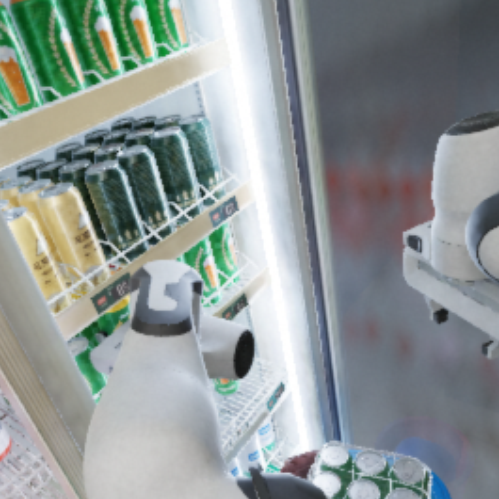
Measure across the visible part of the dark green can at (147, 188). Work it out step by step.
Physical size ≈ 14.2 cm
Edge pixels: (131, 147), (161, 225)
Size in the image = √((161 − 131)² + (225 − 147)²) = 84 px
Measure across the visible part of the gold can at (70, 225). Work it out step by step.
Physical size ≈ 14.5 cm
Edge pixels: (52, 185), (91, 272)
Size in the image = √((91 − 52)² + (272 − 185)²) = 95 px
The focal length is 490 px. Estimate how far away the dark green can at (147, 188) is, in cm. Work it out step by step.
Depth = focal length × physical size / size in the image = 490 × 14.2 / 84 = 82.8 cm
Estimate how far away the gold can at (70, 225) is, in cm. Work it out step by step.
Depth = focal length × physical size / size in the image = 490 × 14.5 / 95 = 74.8 cm
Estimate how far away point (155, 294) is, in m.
0.537
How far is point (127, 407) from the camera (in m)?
0.348
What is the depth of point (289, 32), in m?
0.752
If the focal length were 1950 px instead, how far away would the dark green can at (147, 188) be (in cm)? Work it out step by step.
Depth = focal length × physical size / size in the image = 1950 × 14.2 / 84 = 329.6 cm
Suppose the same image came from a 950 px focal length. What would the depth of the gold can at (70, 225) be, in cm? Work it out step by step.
Depth = focal length × physical size / size in the image = 950 × 14.5 / 95 = 145.0 cm
